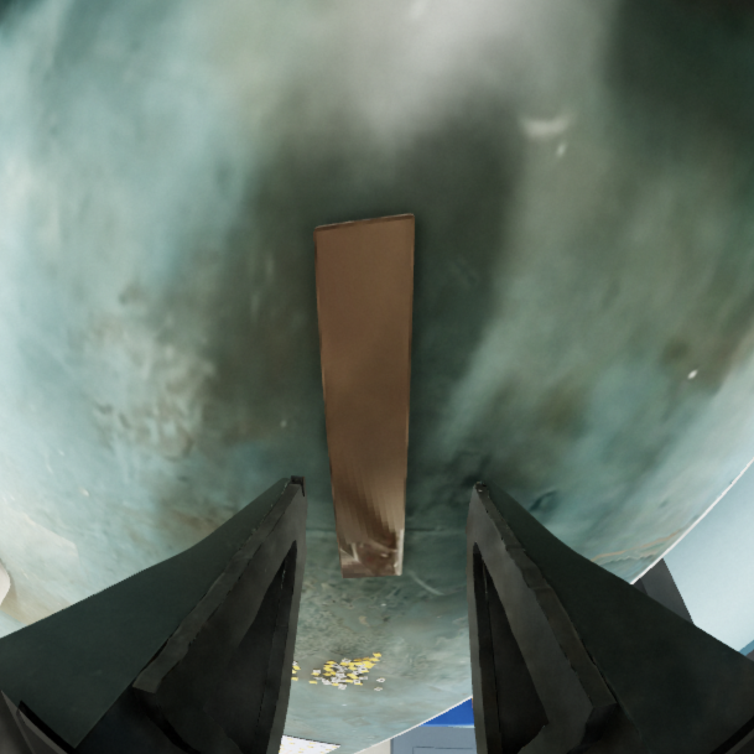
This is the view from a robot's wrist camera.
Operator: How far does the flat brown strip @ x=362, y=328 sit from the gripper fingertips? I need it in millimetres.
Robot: About 39 mm straight-line.
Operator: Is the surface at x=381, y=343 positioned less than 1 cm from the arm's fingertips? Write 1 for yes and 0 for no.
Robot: 0
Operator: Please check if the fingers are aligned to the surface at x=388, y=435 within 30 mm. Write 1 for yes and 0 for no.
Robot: 1
